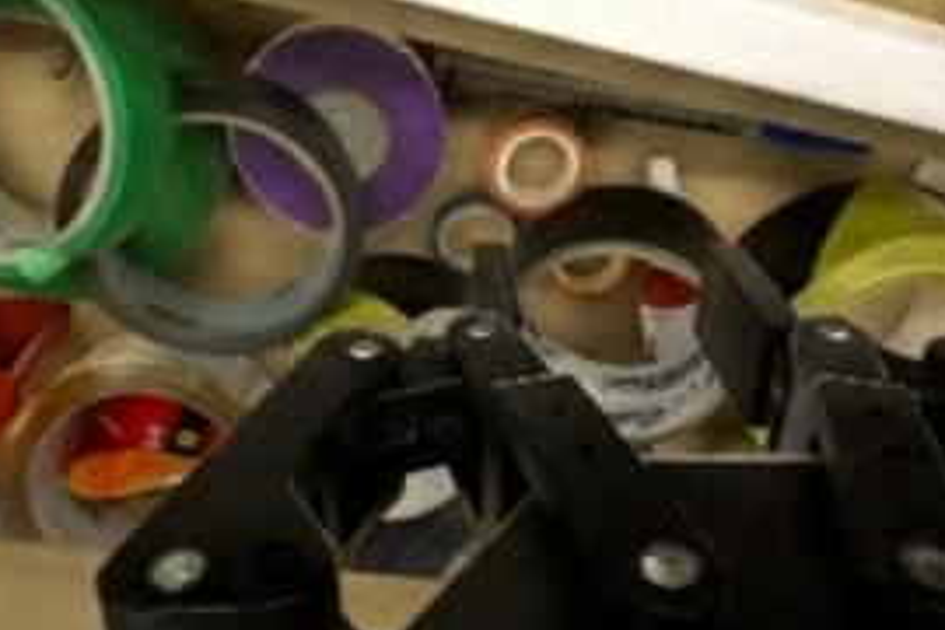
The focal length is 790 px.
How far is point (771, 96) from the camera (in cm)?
21.3
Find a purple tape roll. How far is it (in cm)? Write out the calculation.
Pixel: (390, 96)
Endpoints: (300, 21), (427, 192)
Size in the image = sqrt((427 - 300)^2 + (192 - 21)^2) = 213 px
Real size ≈ 6.9 cm
Distance = focal length * real size / size in the image = 790 * 6.9 / 213 = 25.6 cm
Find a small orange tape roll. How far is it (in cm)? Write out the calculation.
Pixel: (544, 127)
Endpoints: (490, 188), (580, 134)
Size in the image = sqrt((580 - 490)^2 + (188 - 134)^2) = 105 px
Real size ≈ 3.7 cm
Distance = focal length * real size / size in the image = 790 * 3.7 / 105 = 27.8 cm
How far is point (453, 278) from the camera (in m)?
0.310
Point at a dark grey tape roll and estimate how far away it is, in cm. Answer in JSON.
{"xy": [236, 96], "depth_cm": 23.2}
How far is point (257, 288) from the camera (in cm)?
32.0
